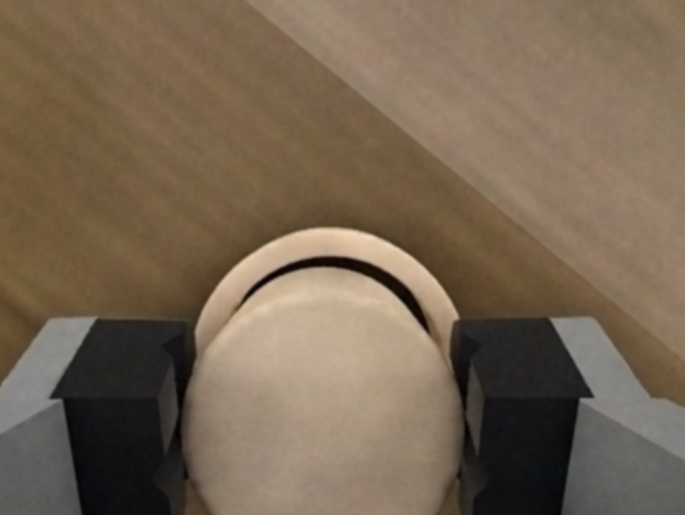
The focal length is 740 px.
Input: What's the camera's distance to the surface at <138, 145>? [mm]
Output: 116 millimetres, roughly.
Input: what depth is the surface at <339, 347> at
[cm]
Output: 7.4 centimetres.
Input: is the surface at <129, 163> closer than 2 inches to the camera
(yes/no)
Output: No
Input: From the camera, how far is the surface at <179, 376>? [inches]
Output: Depth: 3.0 inches.
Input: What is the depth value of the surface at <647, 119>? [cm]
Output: 11.7 centimetres.
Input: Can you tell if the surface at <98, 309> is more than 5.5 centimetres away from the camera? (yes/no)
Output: Yes
